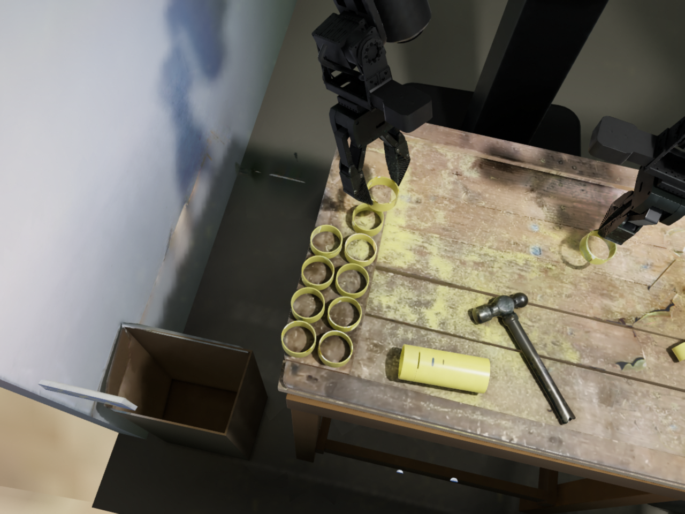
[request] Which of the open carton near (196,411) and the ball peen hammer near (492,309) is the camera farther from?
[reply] The open carton
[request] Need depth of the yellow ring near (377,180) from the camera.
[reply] 970 mm
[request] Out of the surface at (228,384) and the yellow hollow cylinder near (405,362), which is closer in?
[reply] The yellow hollow cylinder near (405,362)
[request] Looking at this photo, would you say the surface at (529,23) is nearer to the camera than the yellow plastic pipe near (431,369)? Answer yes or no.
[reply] No
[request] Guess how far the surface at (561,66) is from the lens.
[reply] 1336 mm
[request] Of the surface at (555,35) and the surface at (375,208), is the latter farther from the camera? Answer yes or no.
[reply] No
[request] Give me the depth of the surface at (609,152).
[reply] 774 mm
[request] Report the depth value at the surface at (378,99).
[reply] 772 mm
